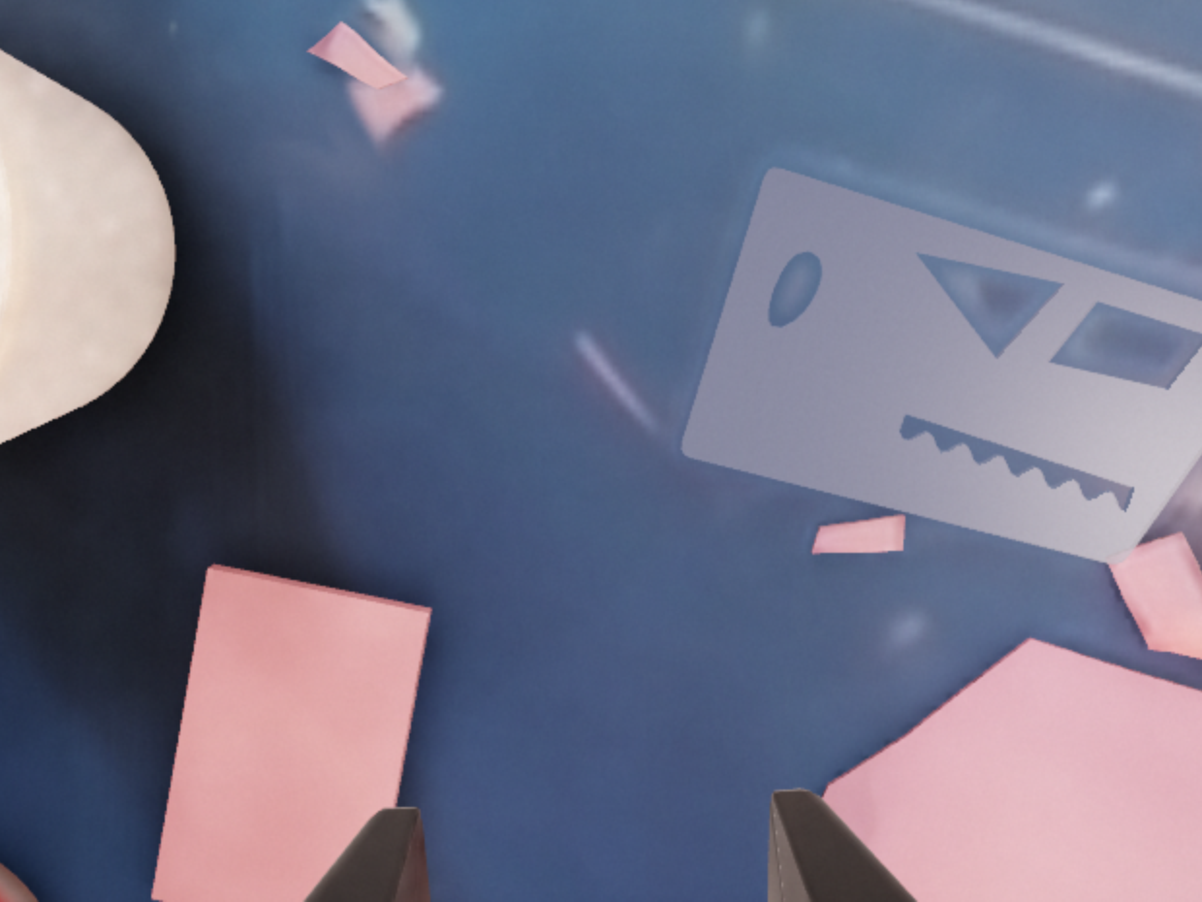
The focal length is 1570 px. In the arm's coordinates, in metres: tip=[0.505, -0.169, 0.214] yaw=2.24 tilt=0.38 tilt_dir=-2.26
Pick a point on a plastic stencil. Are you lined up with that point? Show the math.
Plastic stencil: at (821, 406)
Spot straight below the gripper: (660, 532)
Error right in the image ≈ 0.026 m
Error up in the image ≈ 0.019 m
Image right, in the arm's axes = (cos(yaw), sin(yaw)) = (cos(2.24), sin(2.24)) = (-0.620, 0.784)
Image up, in the arm's axes = (-sin(yaw), cos(yaw)) = (-0.784, -0.620)
Move = error right × image right + error up × image up = 0.026 × (-0.620, 0.784) + 0.019 × (-0.784, -0.620) = (-0.031, 0.009) m
Goal = tip + move = (0.505, -0.169) + (-0.031, 0.009) = (0.474, -0.160) m
Length of the move = √((-0.031)² + 0.009²) = 0.032 m
Lined up (within 0.02 m)? 0.032 ≥ 0.02, so no
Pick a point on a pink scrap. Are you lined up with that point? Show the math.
Pink scrap: at (371, 72)
Spot straight below the gripper: (660, 532)
Error right in the image ≈ -0.040 m
Error up in the image ≈ 0.071 m
Image right, in the arm's axes = (cos(yaw), sin(yaw)) = (cos(2.24), sin(2.24)) = (-0.620, 0.784)
Image up, in the arm's axes = (-sin(yaw), cos(yaw)) = (-0.784, -0.620)
Move = error right × image right + error up × image up = -0.040 × (-0.620, 0.784) + 0.071 × (-0.784, -0.620) = (-0.031, -0.075) m
Goal = tip + move = (0.505, -0.169) + (-0.031, -0.075) = (0.474, -0.244) m
Length of the move = √((-0.031)² + (-0.075)²) = 0.081 m
Lined up (within 0.02 m)? 0.081 ≥ 0.02, so no
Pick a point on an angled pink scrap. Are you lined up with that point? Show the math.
Angled pink scrap: at (1142, 579)
Spot straight below the gripper: (660, 532)
Error right in the image ≈ 0.071 m
Error up in the image ≈ -0.008 m
Image right, in the arm's axes = (cos(yaw), sin(yaw)) = (cos(2.24), sin(2.24)) = (-0.620, 0.784)
Image up, in the arm's axes = (-sin(yaw), cos(yaw)) = (-0.784, -0.620)
Move = error right × image right + error up × image up = 0.071 × (-0.620, 0.784) + (-0.008) × (-0.784, -0.620) = (-0.038, 0.061) m
Goal = tip + move = (0.505, -0.169) + (-0.038, 0.061) = (0.467, -0.108) m
Length of the move = √((-0.038)² + 0.061²) = 0.072 m
Lined up (within 0.02 m)? 0.072 ≥ 0.02, so no
